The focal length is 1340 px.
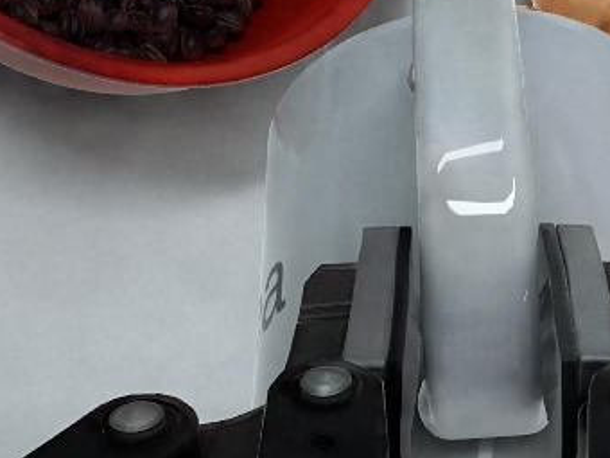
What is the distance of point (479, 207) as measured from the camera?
0.544ft

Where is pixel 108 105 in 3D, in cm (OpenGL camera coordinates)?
(-5.5, 3.5, -38.3)

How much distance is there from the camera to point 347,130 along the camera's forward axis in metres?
0.230

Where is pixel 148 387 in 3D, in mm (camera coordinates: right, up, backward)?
(-40, -41, -358)

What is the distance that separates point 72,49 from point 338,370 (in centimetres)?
19.9

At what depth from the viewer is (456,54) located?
177mm

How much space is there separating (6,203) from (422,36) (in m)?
0.204

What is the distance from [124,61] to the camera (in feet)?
1.068

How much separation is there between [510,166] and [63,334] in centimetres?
21.0

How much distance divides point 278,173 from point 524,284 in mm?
88

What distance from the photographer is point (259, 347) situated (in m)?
0.232

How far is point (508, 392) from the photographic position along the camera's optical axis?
17.1cm

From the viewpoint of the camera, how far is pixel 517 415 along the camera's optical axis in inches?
6.88

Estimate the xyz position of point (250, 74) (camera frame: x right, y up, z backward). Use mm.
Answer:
(-14, 39, -337)

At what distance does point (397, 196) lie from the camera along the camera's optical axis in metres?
0.215

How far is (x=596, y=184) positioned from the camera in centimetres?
21.5
